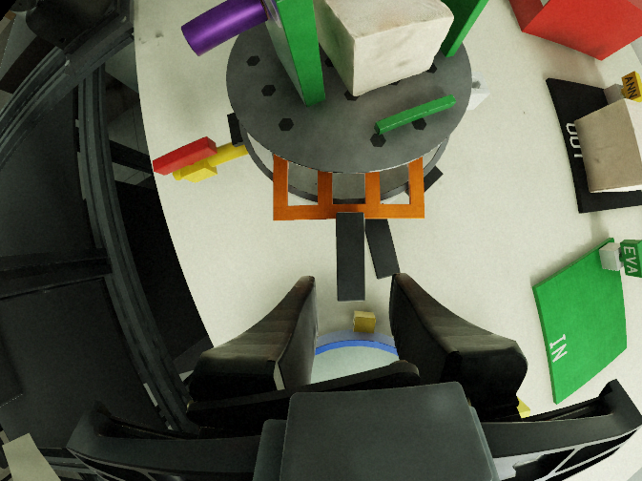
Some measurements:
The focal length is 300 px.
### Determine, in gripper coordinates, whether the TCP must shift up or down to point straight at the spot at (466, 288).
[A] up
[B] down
B

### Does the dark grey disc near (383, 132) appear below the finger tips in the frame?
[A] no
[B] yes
A

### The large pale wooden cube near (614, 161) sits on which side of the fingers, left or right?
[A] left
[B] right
B

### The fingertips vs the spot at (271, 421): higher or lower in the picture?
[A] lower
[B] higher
B

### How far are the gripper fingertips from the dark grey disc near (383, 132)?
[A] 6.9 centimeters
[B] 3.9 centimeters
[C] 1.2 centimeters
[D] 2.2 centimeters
A

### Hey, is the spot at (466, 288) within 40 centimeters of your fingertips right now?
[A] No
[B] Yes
B

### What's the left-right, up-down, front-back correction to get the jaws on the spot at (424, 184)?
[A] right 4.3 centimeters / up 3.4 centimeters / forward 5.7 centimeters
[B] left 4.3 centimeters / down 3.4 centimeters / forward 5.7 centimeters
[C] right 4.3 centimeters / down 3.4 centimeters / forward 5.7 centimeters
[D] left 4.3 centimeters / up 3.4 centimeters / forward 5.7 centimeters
A

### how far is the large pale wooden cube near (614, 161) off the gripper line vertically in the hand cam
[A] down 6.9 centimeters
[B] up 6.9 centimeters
B

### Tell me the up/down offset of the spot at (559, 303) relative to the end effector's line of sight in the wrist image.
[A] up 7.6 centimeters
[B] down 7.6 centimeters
B

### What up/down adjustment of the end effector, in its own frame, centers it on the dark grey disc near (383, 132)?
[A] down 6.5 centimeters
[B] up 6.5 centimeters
B

